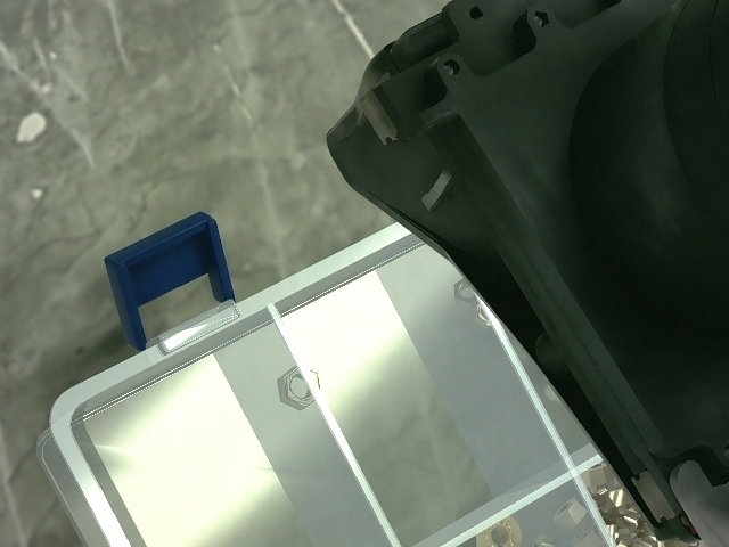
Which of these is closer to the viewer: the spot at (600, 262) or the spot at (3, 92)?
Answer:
spot at (600, 262)
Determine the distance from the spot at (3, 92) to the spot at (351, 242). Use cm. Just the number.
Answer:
9.0
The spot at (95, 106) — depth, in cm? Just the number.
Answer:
59.5
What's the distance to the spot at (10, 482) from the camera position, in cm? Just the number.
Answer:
56.7
